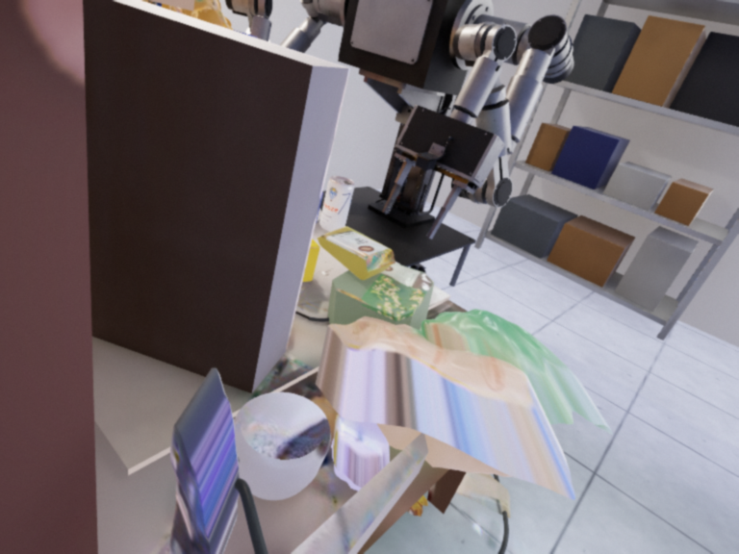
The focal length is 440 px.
- Please report the distance between the lens and the white drink can located at (330, 220). Answer in inches.
- roughly 38 inches
- For the log: distance between the tea box located at (352, 246) and the green plastic bag located at (487, 338) (inches)?
- roughly 10 inches
- Please compute the straight-line distance between the crumpled bag located at (433, 400) and the white drink can located at (330, 220). Answer in inches.
- roughly 22 inches
- Depth estimate for the green plastic bag located at (487, 338), please. Answer in inches.
- roughly 23 inches
- Relative to the camera, is the surface at (452, 97) farther off than the tea box located at (352, 246)?
- yes
- Find the distance between the crumpled bag located at (433, 400) and the camera. Answer in inches.
- roughly 19 inches
- For this image, is the surface at (284, 344) less than 50 inches away from the camera?
- yes
- Depth estimate for the surface at (553, 243), please. Answer in inches.
- roughly 94 inches
